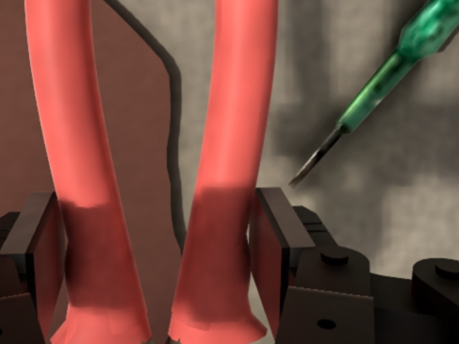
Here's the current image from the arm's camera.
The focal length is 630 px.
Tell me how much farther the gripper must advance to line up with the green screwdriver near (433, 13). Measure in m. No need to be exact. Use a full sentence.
The green screwdriver near (433, 13) lies ahead of the gripper tips, along the gripper axis, by 0.10 meters.
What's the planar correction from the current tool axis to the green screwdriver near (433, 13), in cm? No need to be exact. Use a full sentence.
Aligning the claw with the green screwdriver near (433, 13) in the end effector's frame takes 11 centimeters right and 5 centimeters up.
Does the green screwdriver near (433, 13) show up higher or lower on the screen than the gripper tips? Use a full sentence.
In the 2D image, the green screwdriver near (433, 13) appears higher than the gripper tips.
